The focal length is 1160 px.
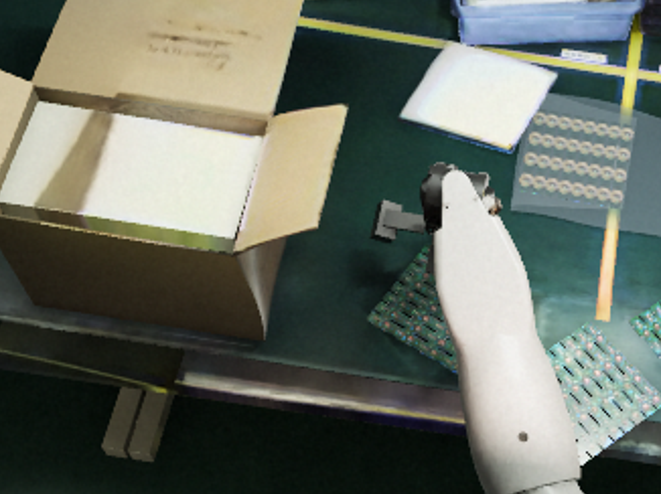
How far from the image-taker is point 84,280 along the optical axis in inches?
53.22

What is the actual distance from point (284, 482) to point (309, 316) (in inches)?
31.12

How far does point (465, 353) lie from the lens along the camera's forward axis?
1.15 meters

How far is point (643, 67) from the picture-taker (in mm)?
1588

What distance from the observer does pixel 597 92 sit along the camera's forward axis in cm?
156.9

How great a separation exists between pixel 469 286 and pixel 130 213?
377 millimetres

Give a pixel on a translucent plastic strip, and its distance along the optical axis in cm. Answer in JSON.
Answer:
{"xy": [613, 175], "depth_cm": 148.1}

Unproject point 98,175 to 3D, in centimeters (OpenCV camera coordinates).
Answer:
(-24.5, -7.4, 131.5)

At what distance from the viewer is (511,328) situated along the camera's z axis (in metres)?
1.14

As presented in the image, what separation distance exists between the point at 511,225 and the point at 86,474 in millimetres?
1061

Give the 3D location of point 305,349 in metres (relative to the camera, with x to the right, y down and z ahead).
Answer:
(-0.029, 0.121, 1.383)

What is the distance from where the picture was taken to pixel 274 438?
2.17 metres

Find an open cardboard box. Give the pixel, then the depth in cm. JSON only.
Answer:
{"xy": [222, 75], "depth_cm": 135.6}

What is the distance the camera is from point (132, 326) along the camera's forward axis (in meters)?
1.42

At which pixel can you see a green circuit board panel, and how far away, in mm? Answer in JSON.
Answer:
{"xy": [582, 409], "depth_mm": 1307}

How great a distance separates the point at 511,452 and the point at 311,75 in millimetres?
698

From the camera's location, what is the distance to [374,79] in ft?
5.26
